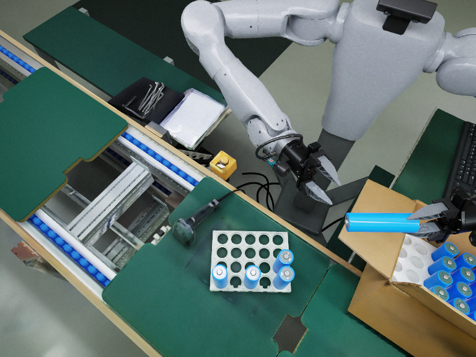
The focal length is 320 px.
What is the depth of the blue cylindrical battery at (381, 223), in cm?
65.7
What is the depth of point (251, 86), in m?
0.79
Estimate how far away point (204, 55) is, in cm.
79.6
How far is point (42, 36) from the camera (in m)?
1.49
